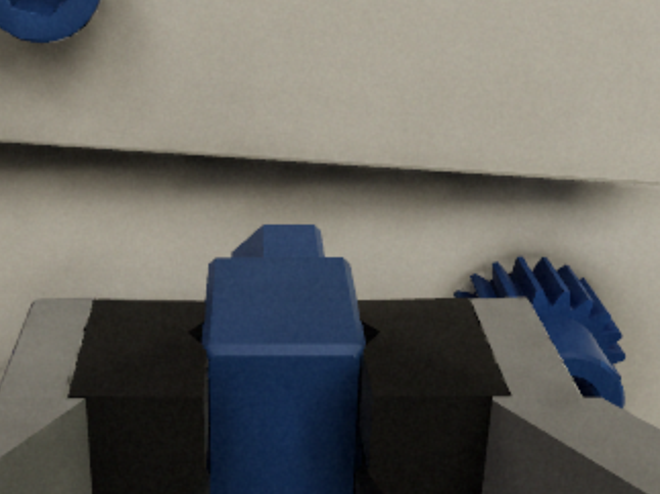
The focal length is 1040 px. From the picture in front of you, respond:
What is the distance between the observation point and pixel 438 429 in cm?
7.4

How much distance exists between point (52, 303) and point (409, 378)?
0.096ft

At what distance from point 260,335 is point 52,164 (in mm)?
67

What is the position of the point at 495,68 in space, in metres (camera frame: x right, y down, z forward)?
(0.019, -0.021, 0.120)

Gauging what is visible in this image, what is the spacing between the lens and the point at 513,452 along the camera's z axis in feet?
0.236

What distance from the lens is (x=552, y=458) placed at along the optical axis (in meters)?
0.069

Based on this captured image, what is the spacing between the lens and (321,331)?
79 mm

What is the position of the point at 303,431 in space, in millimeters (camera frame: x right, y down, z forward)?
(-2, 14, 80)

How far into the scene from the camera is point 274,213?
0.461ft

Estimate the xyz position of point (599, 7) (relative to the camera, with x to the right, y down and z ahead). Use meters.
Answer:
(0.030, -0.027, 0.118)

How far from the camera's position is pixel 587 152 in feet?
0.412

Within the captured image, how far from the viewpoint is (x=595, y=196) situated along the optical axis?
143 millimetres

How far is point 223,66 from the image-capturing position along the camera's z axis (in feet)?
0.385

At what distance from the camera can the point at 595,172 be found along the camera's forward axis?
0.127 m
